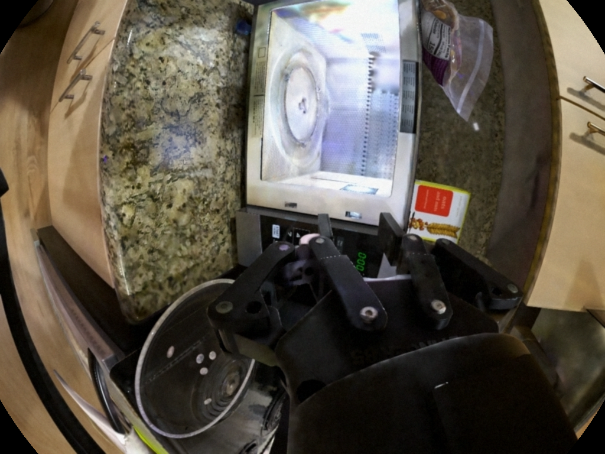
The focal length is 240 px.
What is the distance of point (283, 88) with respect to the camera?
392mm

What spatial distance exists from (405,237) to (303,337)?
8.2cm

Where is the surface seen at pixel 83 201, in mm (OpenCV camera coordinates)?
(-395, -46, 303)

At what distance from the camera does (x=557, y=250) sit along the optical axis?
258 mm

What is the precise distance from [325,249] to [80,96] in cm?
53.2

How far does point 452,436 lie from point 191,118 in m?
0.36

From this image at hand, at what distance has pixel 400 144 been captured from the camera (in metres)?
0.28

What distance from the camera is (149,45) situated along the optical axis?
18.3cm

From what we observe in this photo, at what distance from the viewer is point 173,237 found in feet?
0.97

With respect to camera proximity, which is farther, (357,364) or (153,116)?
(153,116)

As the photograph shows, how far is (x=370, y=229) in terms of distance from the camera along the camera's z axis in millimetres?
324

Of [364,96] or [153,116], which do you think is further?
[364,96]

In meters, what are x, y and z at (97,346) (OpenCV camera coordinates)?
(-0.256, 0.149, 0.195)

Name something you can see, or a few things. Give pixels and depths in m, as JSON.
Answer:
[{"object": "round microwave fitting", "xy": [285, 77], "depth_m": 0.369}]

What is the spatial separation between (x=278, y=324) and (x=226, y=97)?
14.49 inches

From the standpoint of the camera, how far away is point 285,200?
0.37 meters

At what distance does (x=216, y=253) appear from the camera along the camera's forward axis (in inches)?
15.32

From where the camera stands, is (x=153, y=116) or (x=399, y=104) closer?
(x=153, y=116)
